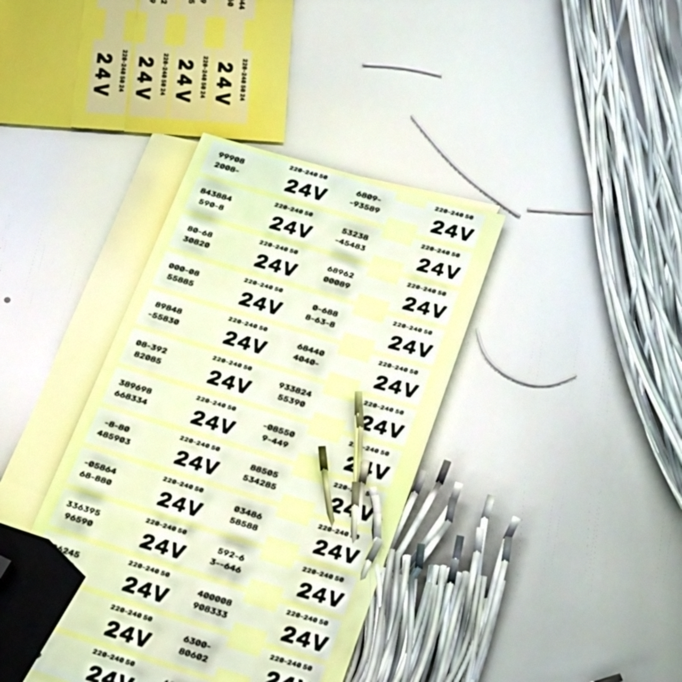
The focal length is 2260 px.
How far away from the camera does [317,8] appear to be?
0.890 metres

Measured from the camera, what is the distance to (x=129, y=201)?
848 mm

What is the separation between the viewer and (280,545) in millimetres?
789

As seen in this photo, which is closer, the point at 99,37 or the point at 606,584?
the point at 606,584

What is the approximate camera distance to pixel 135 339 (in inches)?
32.29

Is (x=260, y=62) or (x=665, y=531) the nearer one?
(x=665, y=531)

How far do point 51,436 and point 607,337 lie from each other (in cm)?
20.8

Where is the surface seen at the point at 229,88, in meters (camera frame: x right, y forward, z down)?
(-0.043, 0.870, -0.097)

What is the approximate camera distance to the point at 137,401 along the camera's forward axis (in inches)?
31.88

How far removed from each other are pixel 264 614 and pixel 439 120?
213 mm

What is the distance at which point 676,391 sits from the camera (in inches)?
31.89

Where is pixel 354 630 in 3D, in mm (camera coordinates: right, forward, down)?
(5, 774, 99)

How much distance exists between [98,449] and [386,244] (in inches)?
5.27

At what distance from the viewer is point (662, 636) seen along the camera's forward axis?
0.790 m

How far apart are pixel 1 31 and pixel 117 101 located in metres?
0.055

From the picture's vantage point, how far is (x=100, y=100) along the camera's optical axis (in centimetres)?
86.4

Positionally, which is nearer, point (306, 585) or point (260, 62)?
point (306, 585)

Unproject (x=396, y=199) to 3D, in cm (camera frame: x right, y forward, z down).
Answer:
(2.1, 85.1, -5.4)

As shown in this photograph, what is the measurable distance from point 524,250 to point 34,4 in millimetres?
214

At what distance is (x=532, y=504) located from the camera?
2.650 ft
